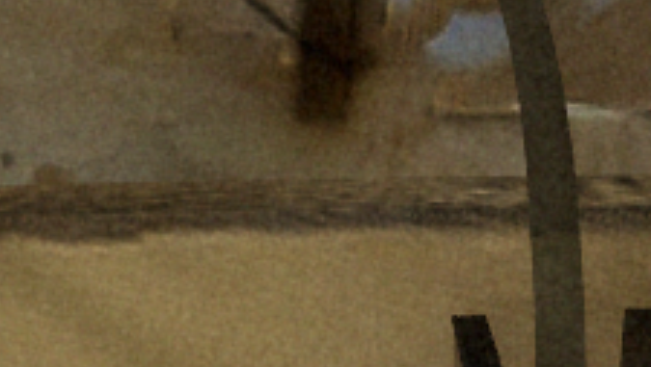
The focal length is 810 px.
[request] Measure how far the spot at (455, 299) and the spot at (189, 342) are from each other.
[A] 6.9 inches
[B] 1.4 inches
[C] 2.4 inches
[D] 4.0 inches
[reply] [C]
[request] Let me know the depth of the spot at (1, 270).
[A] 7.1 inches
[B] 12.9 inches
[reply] [A]
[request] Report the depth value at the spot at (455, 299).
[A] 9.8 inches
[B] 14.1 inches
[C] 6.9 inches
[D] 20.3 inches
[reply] [C]
